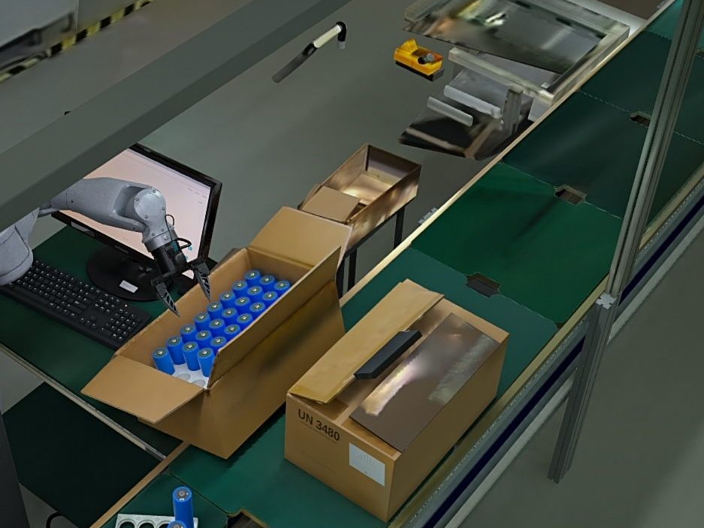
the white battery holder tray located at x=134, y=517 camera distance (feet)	8
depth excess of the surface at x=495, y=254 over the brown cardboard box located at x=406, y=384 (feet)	2
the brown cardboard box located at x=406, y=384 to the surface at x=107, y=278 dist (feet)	3
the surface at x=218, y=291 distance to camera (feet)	10
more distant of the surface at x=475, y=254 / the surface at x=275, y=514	surface at x=475, y=254
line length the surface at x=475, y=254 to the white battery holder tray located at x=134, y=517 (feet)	4
